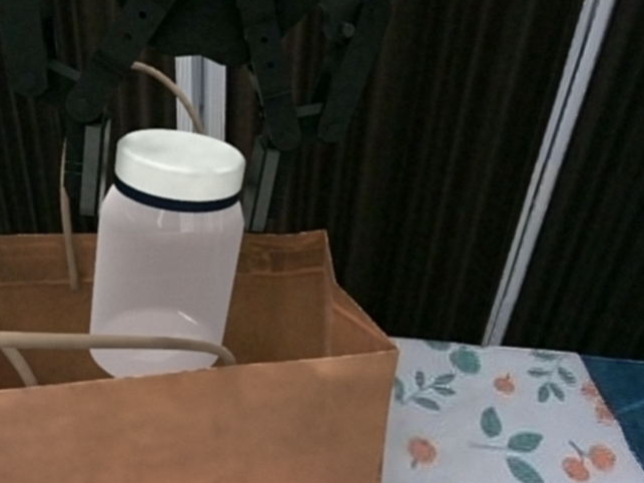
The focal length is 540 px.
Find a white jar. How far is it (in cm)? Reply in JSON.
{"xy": [158, 260], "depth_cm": 20.6}
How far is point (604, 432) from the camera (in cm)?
51.9
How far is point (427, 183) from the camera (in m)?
0.805
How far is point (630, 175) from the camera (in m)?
0.769
